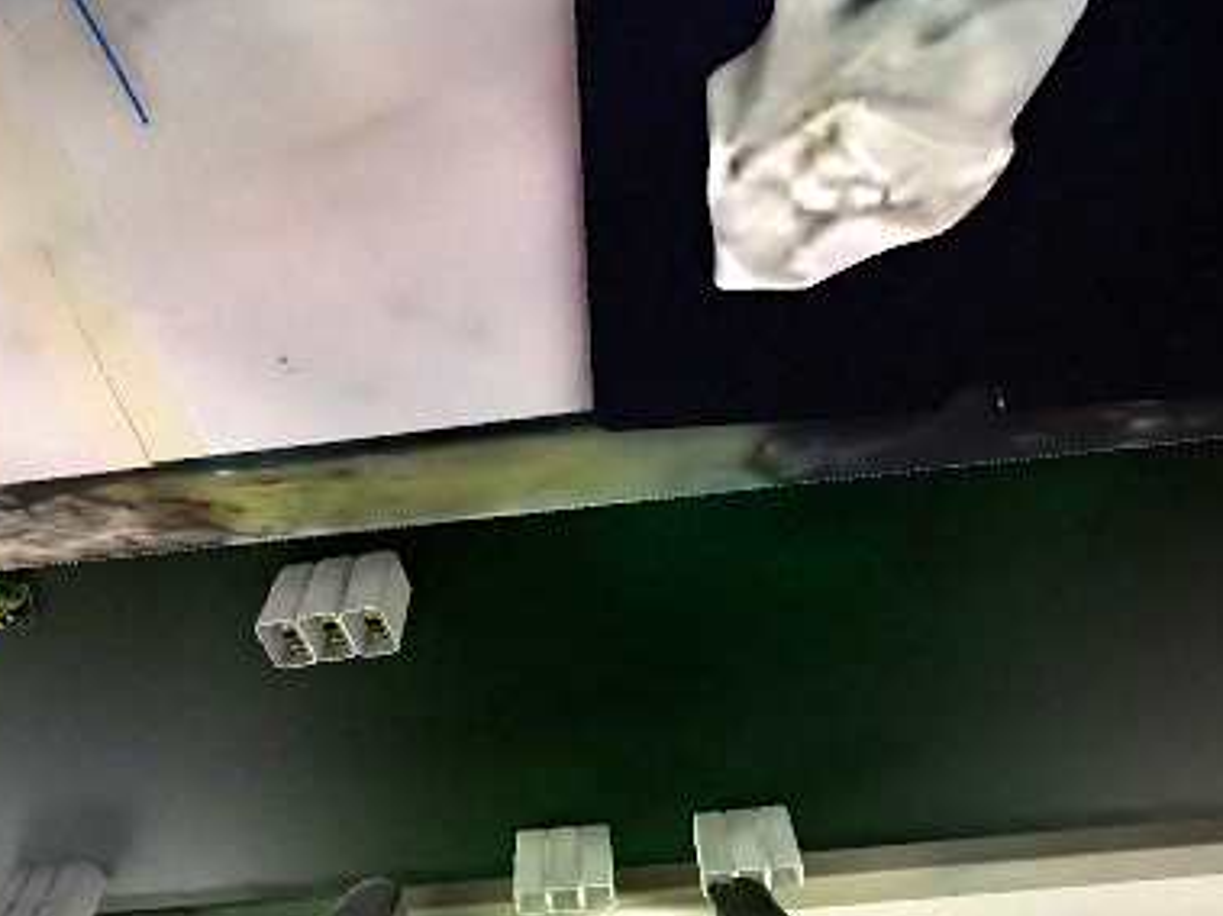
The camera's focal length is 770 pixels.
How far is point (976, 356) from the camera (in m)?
0.366
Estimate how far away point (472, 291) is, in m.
0.349
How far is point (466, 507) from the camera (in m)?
0.416
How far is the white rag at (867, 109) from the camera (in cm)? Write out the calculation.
True span ≈ 12.3 cm
Edge pixels: (706, 109), (1019, 109)
Apparent span = 1019 − 706 = 313 px
Distance from the camera = focal length × true span ÷ apparent span = 770 × 12.3 ÷ 313 = 30.3 cm
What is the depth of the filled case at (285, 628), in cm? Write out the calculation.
True span ≈ 5.7 cm
Edge pixels: (285, 567), (285, 667)
Apparent span = 667 − 567 = 100 px
Distance from the camera = focal length × true span ÷ apparent span = 770 × 5.7 ÷ 100 = 43.9 cm
